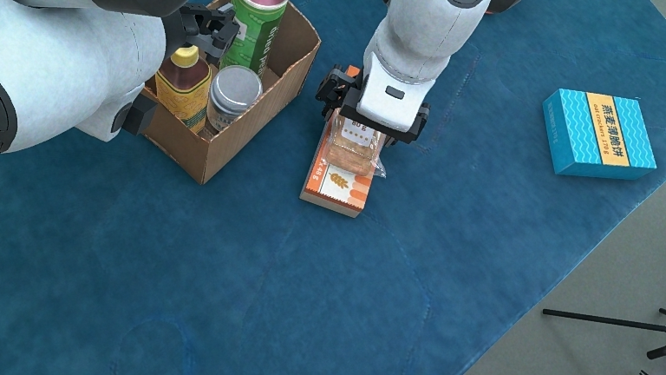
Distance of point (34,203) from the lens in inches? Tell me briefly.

Maybe 31.4 inches.

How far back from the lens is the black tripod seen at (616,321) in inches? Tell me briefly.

Close to 64.3 inches.

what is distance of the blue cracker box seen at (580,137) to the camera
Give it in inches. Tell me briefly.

Approximately 40.0 inches.

